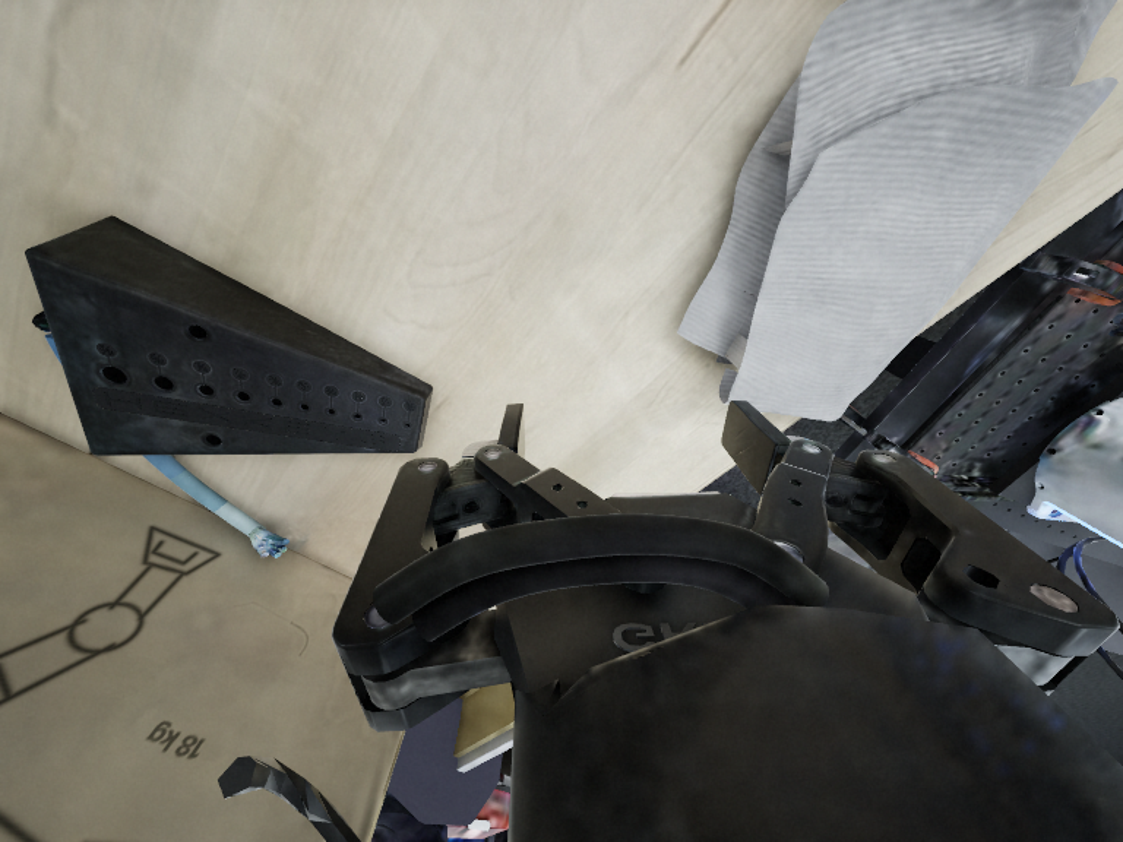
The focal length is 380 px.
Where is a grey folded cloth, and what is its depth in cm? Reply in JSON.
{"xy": [859, 187], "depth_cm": 17.3}
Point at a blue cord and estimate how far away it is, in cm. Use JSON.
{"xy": [202, 493], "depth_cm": 31.2}
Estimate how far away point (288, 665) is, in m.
0.299
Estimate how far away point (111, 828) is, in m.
0.203
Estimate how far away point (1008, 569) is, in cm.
7.7
